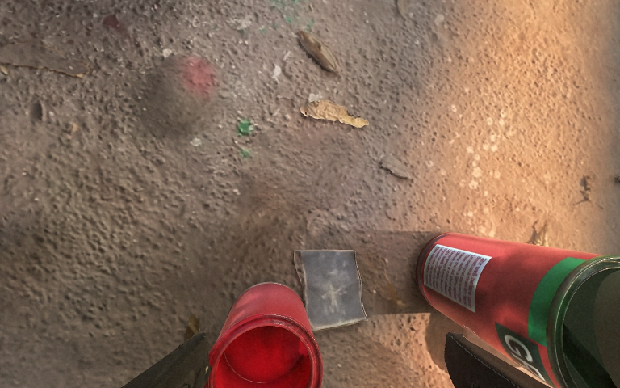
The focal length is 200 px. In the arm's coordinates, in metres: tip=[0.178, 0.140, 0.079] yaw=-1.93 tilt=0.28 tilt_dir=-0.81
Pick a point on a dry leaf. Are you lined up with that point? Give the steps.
Dry leaf: pixel (324, 107)
Where the gripper would land: (300, 259)
Gap right in the image ~ 0.027 m
Gap up in the image ~ 0.162 m
Image right, in the arm's axes = (cos(yaw), sin(yaw)) = (cos(-1.93), sin(-1.93)) = (-0.352, -0.936)
Image up, in the arm's axes = (-sin(yaw), cos(yaw)) = (0.936, -0.352)
Move = gap right * image right + gap up * image up = 0.027 * (-0.352, -0.936) + 0.162 * (0.936, -0.352) = (0.142, -0.082) m
Goal = tip + move = (0.178, 0.140) + (0.142, -0.082) = (0.320, 0.058) m
Distance to move = sqrt(0.142**2 + (-0.082)**2) = 0.164 m
Lined up (within 0.02 m)? 0.164 >= 0.02, so no
